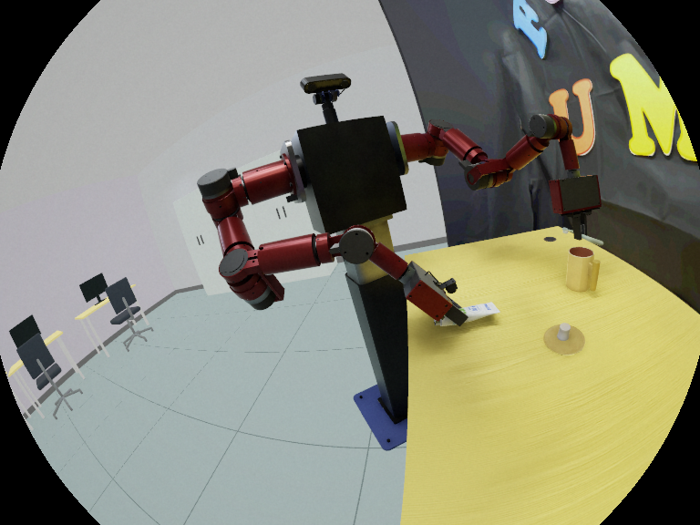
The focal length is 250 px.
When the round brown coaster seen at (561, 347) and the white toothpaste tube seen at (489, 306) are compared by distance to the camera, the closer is the round brown coaster.
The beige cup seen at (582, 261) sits 43.2cm from the camera.
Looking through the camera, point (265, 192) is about 66.8cm away.
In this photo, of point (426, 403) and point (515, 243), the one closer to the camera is point (426, 403).
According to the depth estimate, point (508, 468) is 20.5cm from the camera.
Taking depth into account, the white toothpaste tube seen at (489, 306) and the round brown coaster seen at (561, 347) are 19.7cm apart.
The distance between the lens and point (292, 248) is 44.4cm.
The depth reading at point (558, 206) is 44.4cm.
